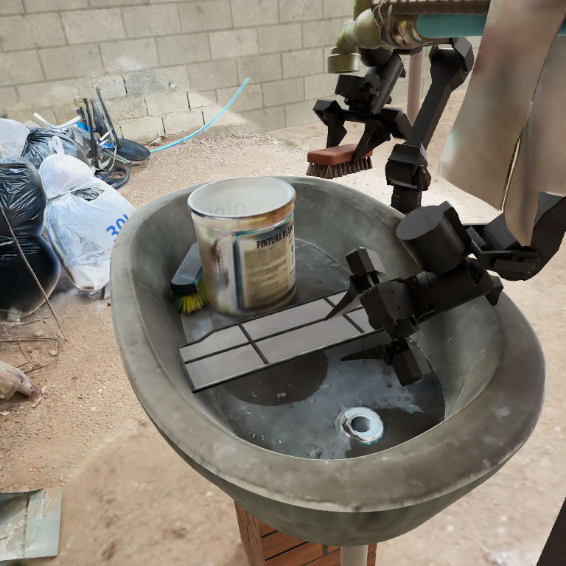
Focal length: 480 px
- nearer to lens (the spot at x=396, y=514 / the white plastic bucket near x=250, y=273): the spot at x=396, y=514
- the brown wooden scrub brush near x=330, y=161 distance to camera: 81 cm
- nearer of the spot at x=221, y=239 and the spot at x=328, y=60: the spot at x=328, y=60
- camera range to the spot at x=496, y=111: 24 cm
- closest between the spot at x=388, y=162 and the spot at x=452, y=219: the spot at x=452, y=219
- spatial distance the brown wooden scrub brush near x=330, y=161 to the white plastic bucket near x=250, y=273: 23 cm
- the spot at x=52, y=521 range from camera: 142 cm
